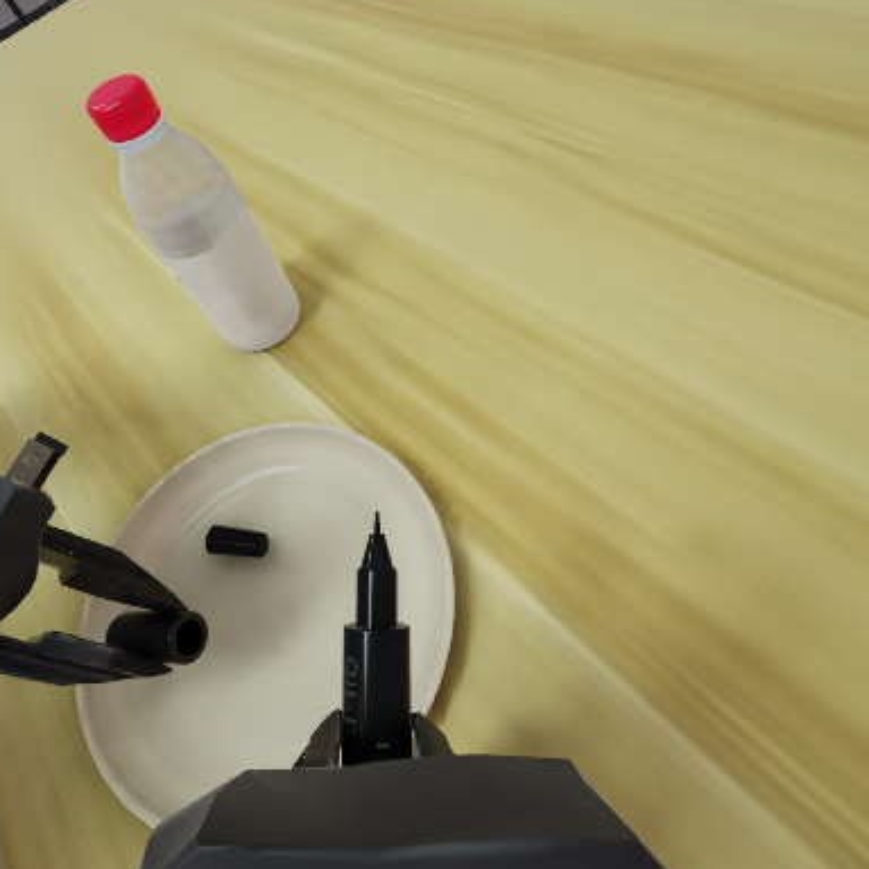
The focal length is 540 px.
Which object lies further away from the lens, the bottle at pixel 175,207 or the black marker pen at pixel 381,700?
The bottle

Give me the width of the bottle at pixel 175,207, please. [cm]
5.7 cm

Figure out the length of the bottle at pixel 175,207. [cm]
14.5 cm

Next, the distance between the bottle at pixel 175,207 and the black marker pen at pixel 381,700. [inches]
10.1 in

